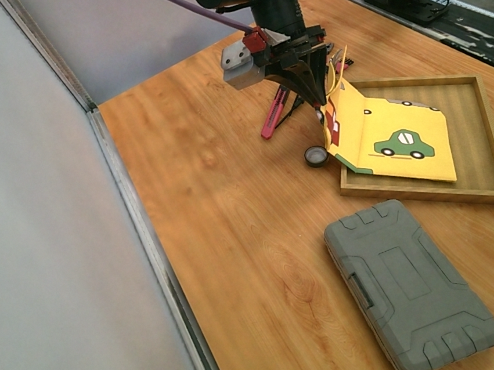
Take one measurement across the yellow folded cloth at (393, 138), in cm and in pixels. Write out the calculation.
Physical size ≈ 23.4 cm
Edges: (328, 92), (455, 182)
Size in the image = sqrt((455 - 328)^2 + (182 - 92)^2) = 156 px
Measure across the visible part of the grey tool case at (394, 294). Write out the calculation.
Physical size ≈ 12.4 cm
Edges: (362, 312), (451, 263)
Size in the image = sqrt((451 - 362)^2 + (312 - 263)^2) = 102 px
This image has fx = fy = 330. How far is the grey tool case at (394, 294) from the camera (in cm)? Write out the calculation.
Distance from the camera = focal length * physical size / size in the image = 330 * 12.4 / 102 = 40.1 cm
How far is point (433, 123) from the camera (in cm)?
55.1
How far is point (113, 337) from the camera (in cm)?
29.1
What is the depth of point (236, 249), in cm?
52.7
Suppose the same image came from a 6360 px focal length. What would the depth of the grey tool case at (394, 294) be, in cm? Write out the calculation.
Distance from the camera = focal length * physical size / size in the image = 6360 * 12.4 / 102 = 773.2 cm
